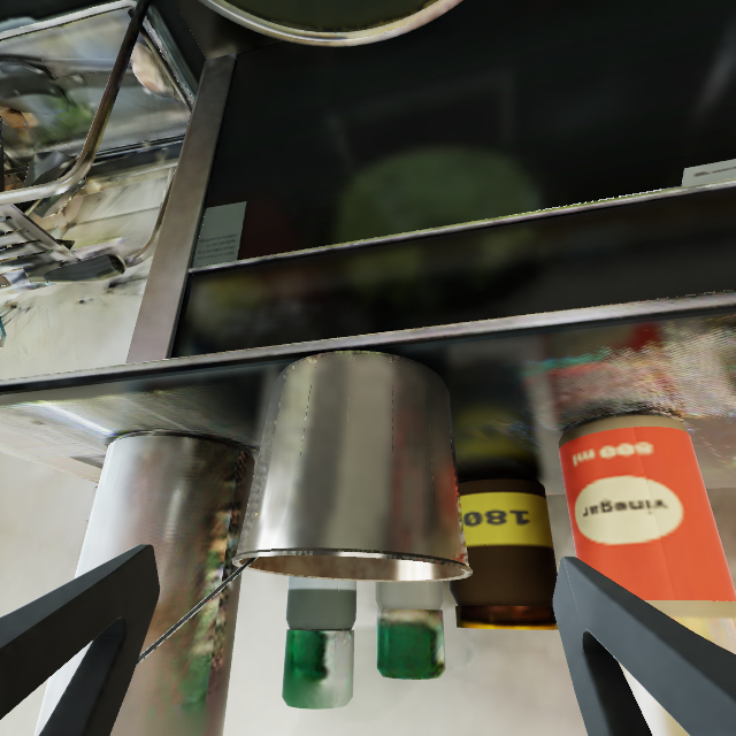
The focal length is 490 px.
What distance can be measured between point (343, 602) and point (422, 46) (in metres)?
0.493

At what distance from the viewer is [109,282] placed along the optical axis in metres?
0.605

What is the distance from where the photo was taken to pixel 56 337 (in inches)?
23.07

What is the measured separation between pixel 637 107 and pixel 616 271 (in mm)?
152

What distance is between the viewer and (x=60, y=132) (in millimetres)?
650

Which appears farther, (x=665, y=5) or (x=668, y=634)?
(x=665, y=5)

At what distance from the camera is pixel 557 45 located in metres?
0.427

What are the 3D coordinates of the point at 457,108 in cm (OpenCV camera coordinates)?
(7.7, -22.5, 42.5)

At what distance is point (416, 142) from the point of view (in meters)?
0.420

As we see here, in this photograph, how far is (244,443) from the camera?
263mm

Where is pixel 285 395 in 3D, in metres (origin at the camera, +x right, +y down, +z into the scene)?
(-0.028, 0.009, 0.165)

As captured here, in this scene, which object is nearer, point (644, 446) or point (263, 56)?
point (644, 446)

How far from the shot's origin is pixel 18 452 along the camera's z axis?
284 millimetres

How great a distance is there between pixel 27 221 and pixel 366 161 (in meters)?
0.301

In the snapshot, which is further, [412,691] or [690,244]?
[412,691]

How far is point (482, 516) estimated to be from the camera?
301 millimetres

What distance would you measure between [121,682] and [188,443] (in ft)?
0.508
